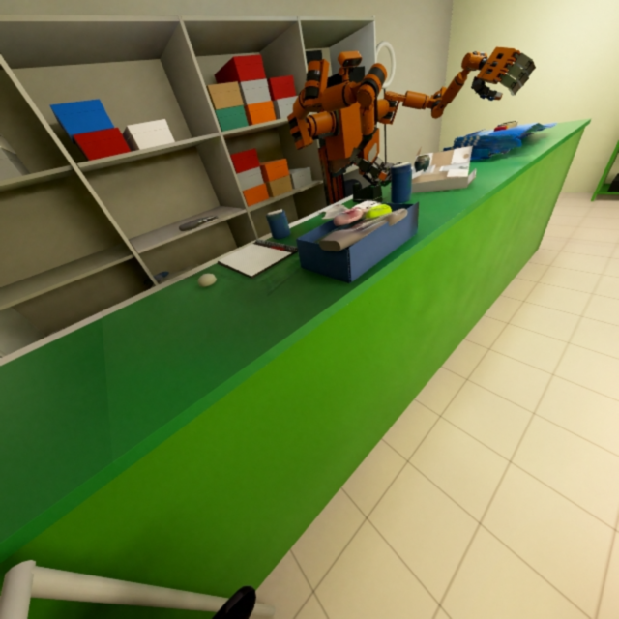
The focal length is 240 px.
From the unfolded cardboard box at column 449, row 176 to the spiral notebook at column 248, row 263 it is 108.9 cm.
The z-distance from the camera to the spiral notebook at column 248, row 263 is 83.8 cm.
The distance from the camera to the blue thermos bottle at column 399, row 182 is 99.0 cm.
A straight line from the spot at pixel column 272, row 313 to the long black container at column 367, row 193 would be 83.9 cm long.
